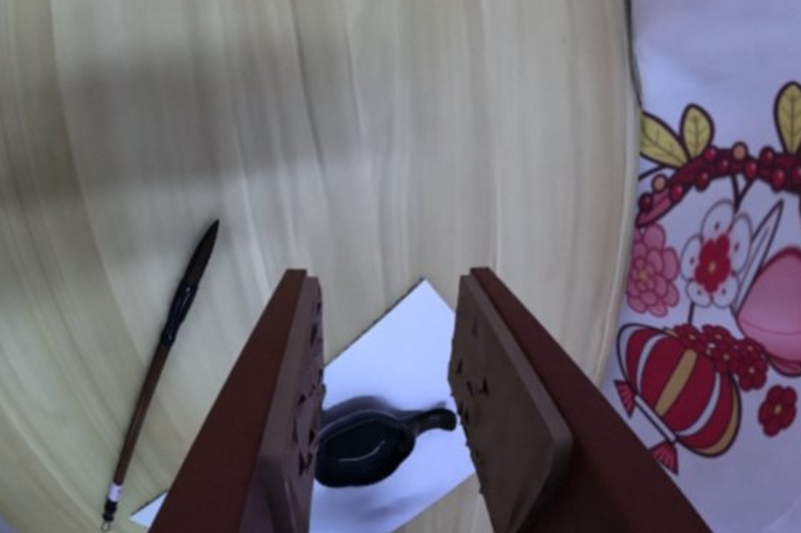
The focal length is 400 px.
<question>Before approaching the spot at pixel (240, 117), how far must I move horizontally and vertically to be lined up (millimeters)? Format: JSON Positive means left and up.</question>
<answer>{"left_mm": 58, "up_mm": 34}</answer>
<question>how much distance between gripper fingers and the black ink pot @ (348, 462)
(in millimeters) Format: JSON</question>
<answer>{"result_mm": 230}</answer>
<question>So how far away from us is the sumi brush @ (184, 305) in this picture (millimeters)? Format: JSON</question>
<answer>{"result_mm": 181}</answer>
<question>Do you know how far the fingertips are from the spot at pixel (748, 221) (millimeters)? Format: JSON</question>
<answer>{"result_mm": 293}</answer>
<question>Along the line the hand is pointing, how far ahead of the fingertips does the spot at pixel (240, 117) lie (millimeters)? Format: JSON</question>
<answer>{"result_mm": 121}</answer>
